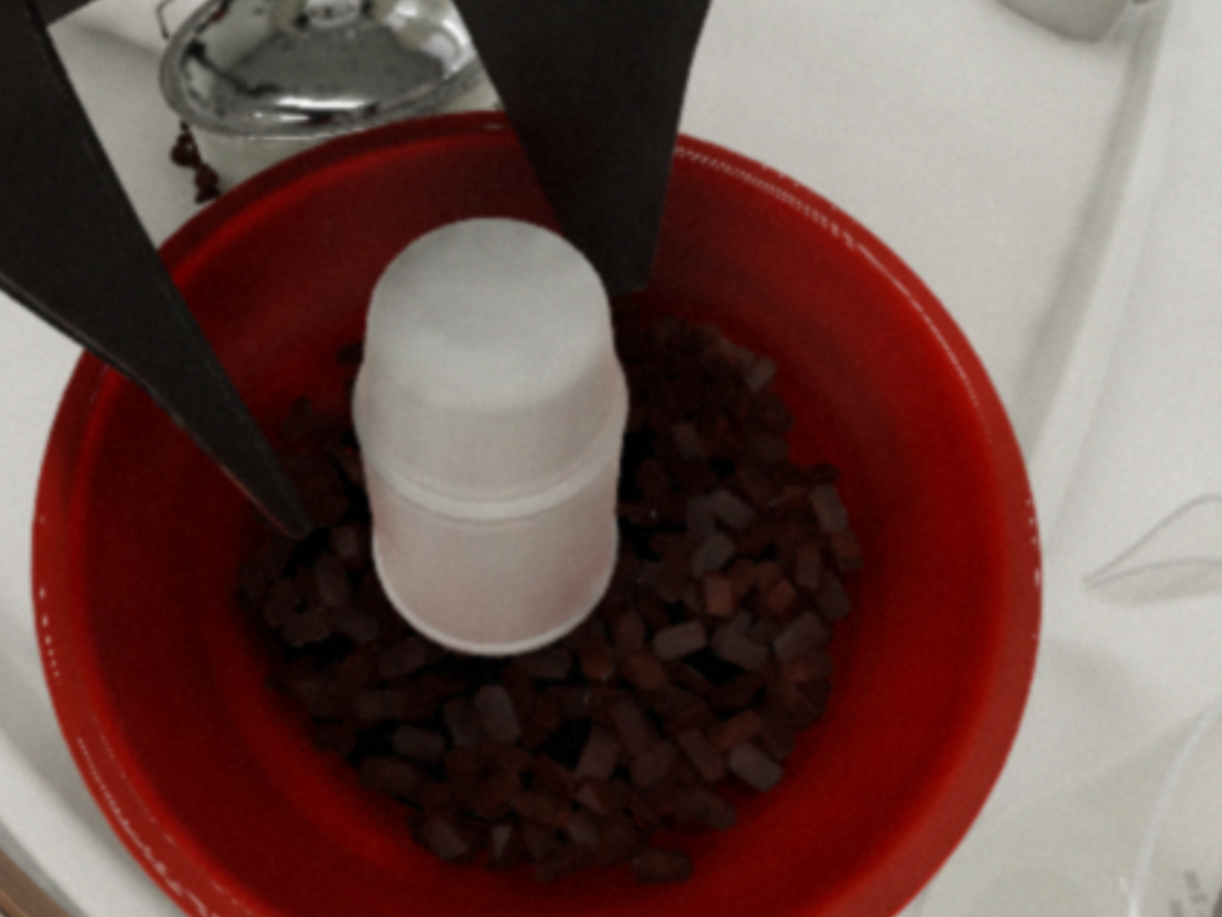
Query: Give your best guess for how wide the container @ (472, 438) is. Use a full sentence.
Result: A gripper closing on the container @ (472, 438) needs an opening of about 0.034 metres.
